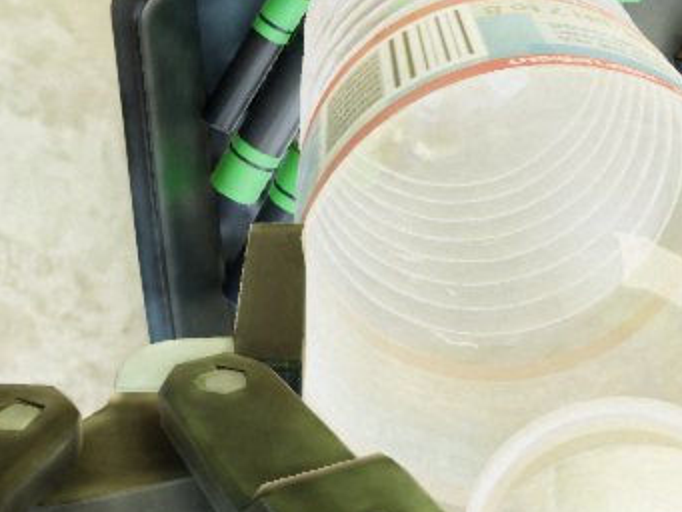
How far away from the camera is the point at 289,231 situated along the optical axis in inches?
6.27

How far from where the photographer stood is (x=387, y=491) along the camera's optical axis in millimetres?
99

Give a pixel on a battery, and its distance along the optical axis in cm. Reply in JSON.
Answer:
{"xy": [241, 67], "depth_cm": 34.7}

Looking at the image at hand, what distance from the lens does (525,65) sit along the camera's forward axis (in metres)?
0.15

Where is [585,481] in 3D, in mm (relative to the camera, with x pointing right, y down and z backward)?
(21, 19, -113)

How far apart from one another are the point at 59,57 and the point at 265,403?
0.867ft

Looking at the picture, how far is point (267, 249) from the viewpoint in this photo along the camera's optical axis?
0.15m

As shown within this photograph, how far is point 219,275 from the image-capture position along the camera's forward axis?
377 millimetres

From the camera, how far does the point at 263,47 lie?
1.129 ft

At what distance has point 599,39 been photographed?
0.554 feet

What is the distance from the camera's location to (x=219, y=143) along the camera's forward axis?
0.37 m

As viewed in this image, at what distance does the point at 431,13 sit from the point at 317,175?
0.03 meters

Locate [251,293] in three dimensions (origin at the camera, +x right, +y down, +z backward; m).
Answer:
(-0.010, 0.004, -0.145)
